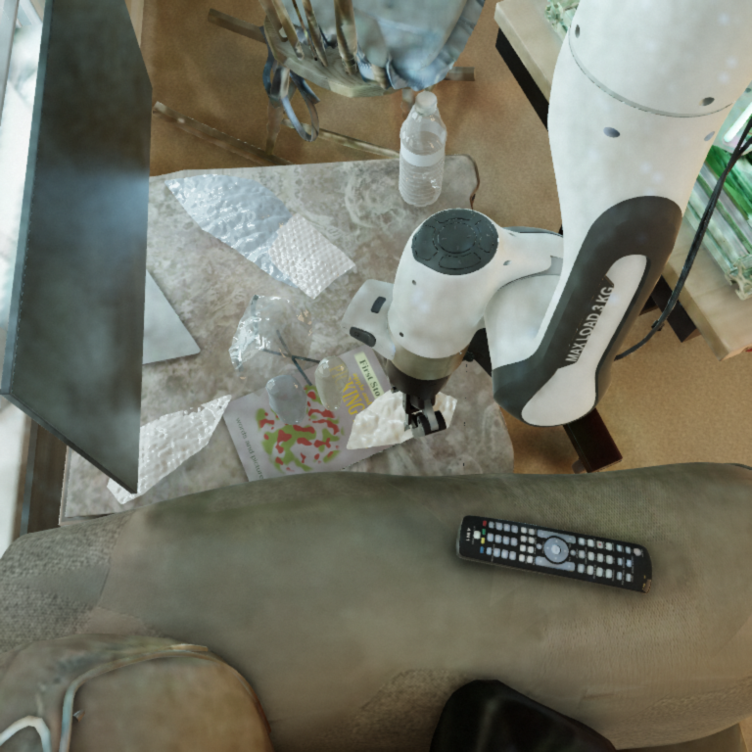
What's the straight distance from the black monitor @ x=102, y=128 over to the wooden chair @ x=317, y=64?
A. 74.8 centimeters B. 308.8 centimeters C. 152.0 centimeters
A.

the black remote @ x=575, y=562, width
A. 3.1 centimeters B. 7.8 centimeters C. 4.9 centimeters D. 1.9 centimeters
C.

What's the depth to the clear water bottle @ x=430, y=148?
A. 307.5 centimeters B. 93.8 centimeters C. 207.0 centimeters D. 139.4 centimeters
B.

